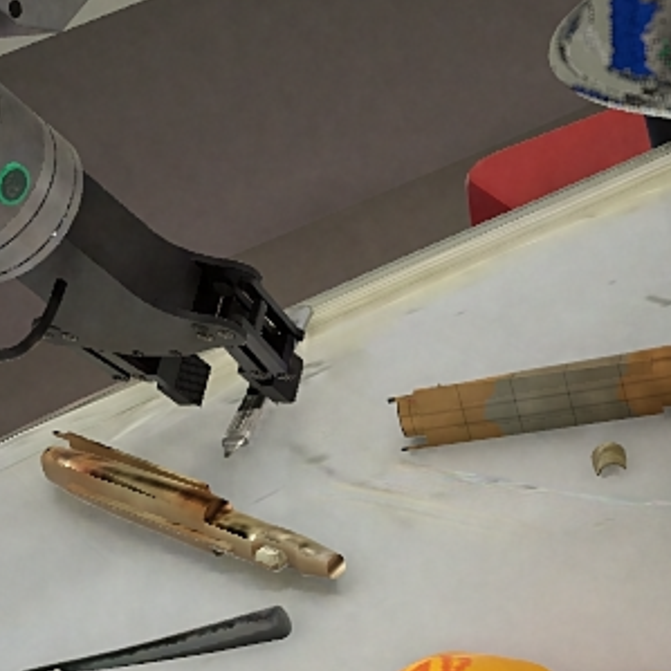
Q1. The spot at pixel (97, 313) is how far from the camera in inches? Answer in a sentence.
A1. The camera is separated from the spot at pixel (97, 313) by 38.4 in.

Q2. How far back from the lens is the black pen at (144, 654) in inches? Answer in a sentence.
A2. The distance from the camera to the black pen at (144, 654) is 35.3 in.

Q3. How far are the spot at pixel (604, 142) and the black pen at (144, 654) from each other in inches? Answer in a sentence.
A3. A straight line from the spot at pixel (604, 142) to the black pen at (144, 654) would be 48.2 in long.

Q4. More than 30 in between the camera and the spot at pixel (497, 499)?
A4. yes

Q5. Length of the straight line joining the spot at pixel (189, 436) and the spot at pixel (582, 308) in inches? Answer in a sentence.
A5. The estimated distance from the spot at pixel (582, 308) to the spot at pixel (189, 436) is 6.2 in.

